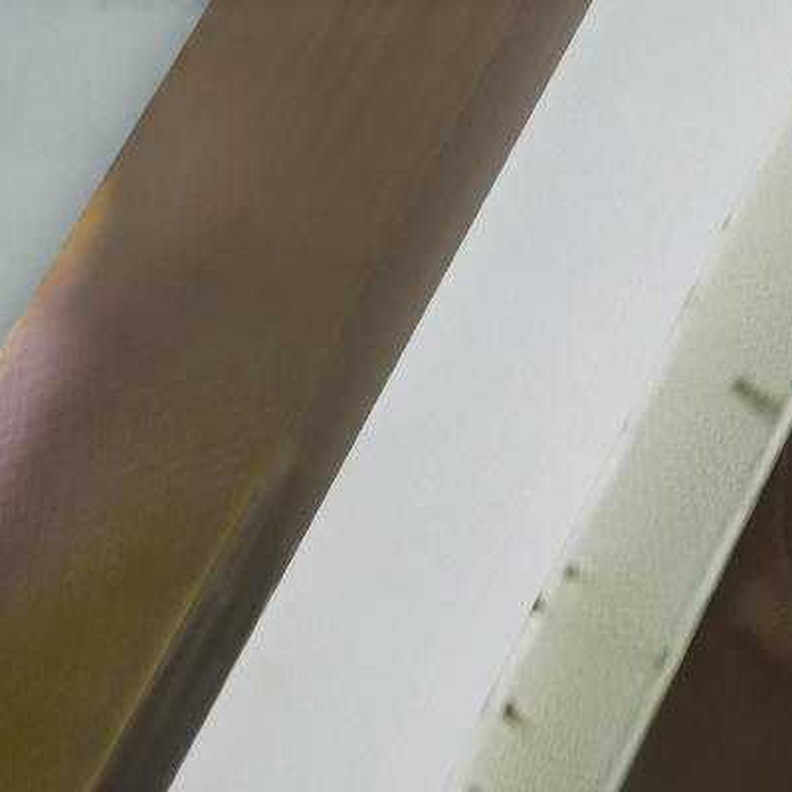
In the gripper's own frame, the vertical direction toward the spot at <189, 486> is down.
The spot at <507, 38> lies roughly 11.4 cm from the fingertips.
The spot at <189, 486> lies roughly 9.5 cm from the fingertips.
